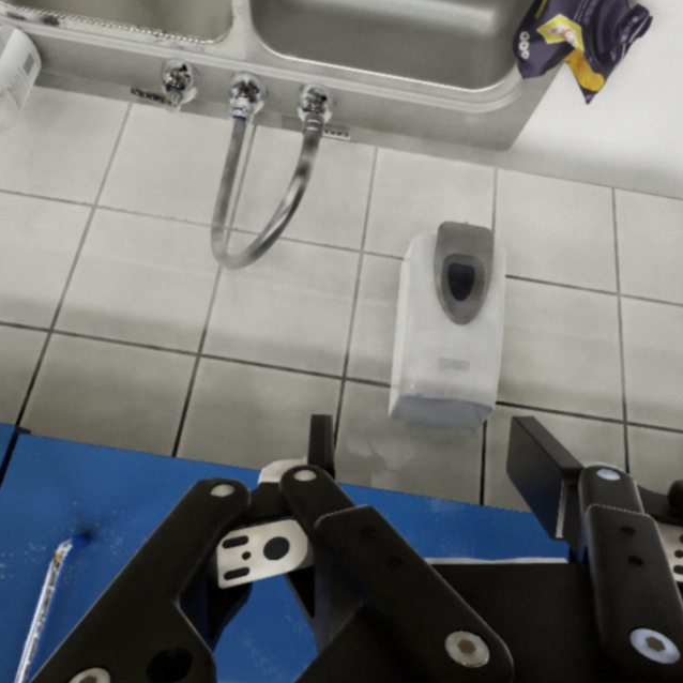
1. Camera distance of the faucet spout at column 217, row 242? Reply in plain English.
I'd say 640mm.
2. Judging by depth only, is the spot at pixel column 248, row 141 nearer to the viewer than the spot at pixel column 262, row 574? Return a boolean.
False
3. The faucet handle at column 175, row 100 and the faucet spout at column 217, row 242: distance? Reply in plain English.
About 245mm apart.
4. what's the real distance the spot at pixel column 479, row 497 to the wall-mounted dispenser at column 467, row 268
Reply in plain English.
My estimate is 300mm.
5. Please tell me the depth of the spot at pixel column 395, row 26 as seen from the camera. Reply in plain English.
The depth is 729mm.
